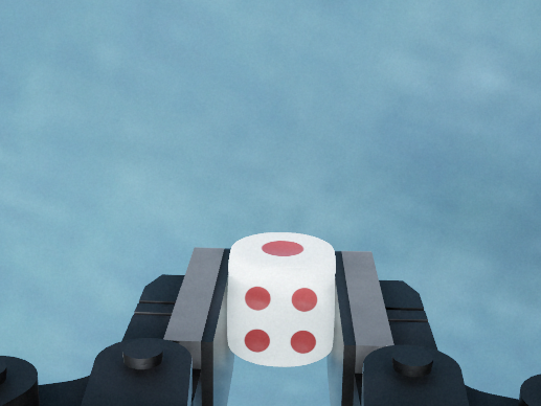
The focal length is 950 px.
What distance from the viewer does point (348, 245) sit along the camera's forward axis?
0.758 ft

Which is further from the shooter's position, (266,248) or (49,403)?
(266,248)

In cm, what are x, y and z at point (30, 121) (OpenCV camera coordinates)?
(-5.7, -1.9, 22.4)

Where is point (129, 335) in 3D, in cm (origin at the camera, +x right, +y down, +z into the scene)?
(-2.0, 1.9, 13.5)

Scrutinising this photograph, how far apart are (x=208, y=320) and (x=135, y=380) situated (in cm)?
2.0

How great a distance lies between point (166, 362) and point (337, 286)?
3.5cm

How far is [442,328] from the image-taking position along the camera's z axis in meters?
0.237

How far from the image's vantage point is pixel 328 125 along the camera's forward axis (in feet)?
0.728

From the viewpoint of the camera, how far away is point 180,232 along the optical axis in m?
0.232

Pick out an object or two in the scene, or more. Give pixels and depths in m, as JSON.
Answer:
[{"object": "white die", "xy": [300, 318], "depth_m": 0.146}]

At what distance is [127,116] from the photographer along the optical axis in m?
0.223

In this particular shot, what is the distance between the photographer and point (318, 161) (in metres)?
0.225

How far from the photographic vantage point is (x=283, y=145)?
8.82 inches

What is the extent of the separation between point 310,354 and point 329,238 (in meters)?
0.085

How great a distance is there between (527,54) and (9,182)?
0.413 feet

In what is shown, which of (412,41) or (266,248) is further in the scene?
(412,41)

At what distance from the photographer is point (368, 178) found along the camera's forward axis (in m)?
0.226

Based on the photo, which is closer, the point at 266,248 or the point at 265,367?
the point at 266,248
